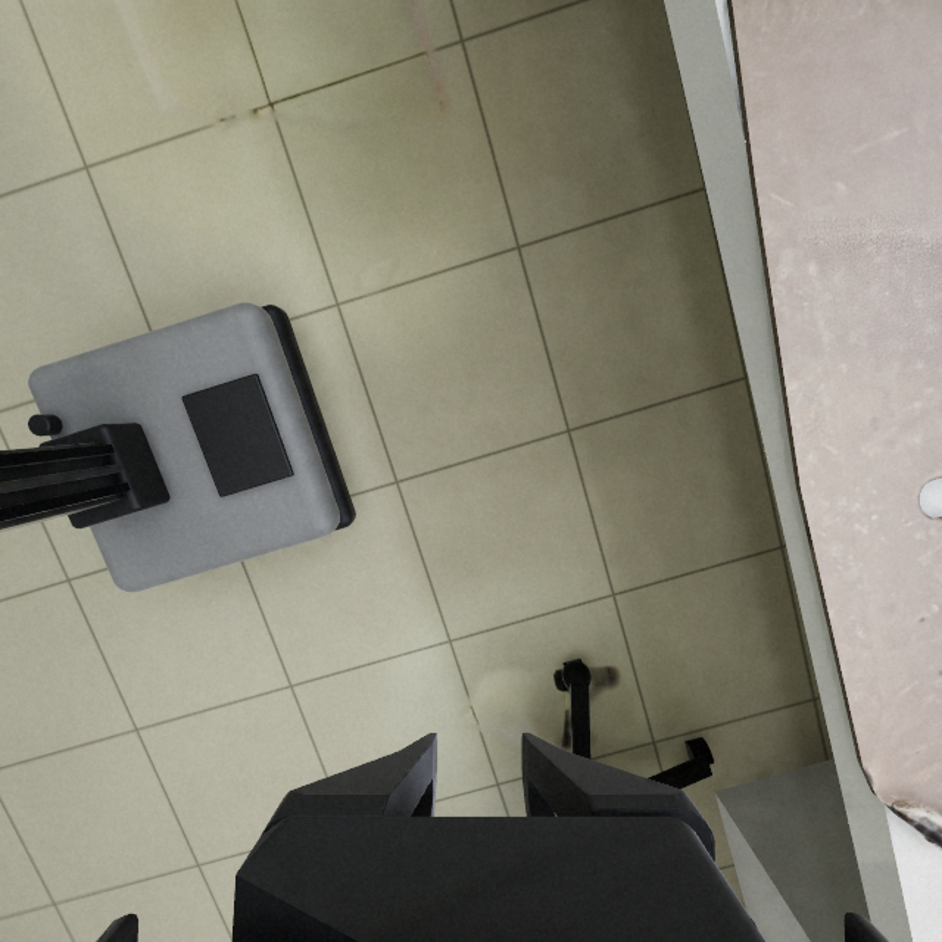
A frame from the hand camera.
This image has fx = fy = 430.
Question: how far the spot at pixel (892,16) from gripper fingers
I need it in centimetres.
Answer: Something like 33.4 cm.

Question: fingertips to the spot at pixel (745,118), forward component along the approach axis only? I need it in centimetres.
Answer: 3.3 cm forward.

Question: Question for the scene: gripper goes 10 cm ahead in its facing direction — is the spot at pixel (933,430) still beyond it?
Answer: No

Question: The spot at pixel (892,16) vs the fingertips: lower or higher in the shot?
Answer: The spot at pixel (892,16) is higher in the shot.

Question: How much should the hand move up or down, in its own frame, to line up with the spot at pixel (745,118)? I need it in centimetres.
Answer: The spot at pixel (745,118) is 24.7 cm up.

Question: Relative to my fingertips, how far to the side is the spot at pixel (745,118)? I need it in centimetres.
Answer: Approximately 11.6 cm to the right.

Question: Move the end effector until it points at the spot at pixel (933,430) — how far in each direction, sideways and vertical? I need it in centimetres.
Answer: 21.6 cm to the right and 11.5 cm up in the gripper's frame.

